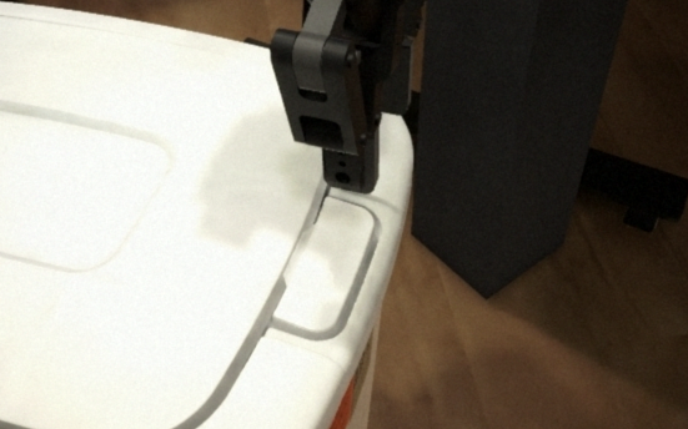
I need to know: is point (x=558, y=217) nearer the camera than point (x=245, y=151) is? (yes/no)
no

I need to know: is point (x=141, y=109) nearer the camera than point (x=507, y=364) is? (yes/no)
yes

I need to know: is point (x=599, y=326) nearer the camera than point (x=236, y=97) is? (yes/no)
no

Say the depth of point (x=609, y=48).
approximately 38.0 inches

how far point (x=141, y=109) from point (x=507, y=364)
approximately 27.1 inches

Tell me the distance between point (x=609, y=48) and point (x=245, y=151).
approximately 22.8 inches

